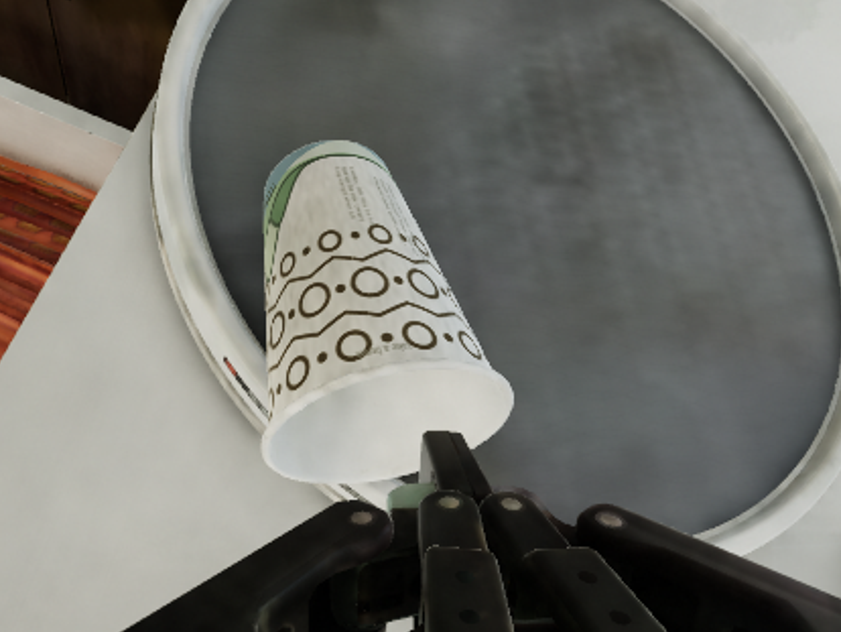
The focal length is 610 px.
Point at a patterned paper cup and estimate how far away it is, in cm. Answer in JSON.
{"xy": [356, 342], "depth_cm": 18.8}
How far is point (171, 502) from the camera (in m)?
0.27
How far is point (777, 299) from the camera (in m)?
0.39
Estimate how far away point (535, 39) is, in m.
0.40
